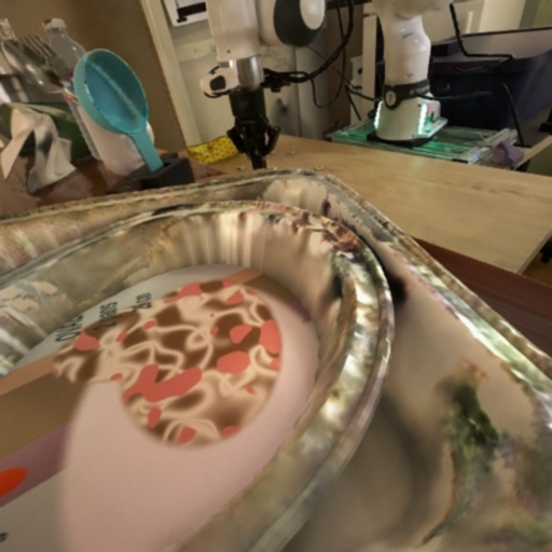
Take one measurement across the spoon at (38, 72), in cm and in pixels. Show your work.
Real size ≈ 3.7 cm
Edge pixels: (29, 82), (49, 63)
Size in the image = √((49 - 29)² + (82 - 63)²) = 28 px
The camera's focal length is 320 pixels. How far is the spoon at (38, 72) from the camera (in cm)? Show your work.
Depth = focal length · real size / size in the image = 320 · 3.7 / 28 = 42.3 cm
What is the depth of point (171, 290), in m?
0.21
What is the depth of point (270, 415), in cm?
13.5
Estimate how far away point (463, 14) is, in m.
1.64
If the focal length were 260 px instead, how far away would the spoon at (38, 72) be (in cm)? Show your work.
Depth = focal length · real size / size in the image = 260 · 3.7 / 28 = 34.4 cm
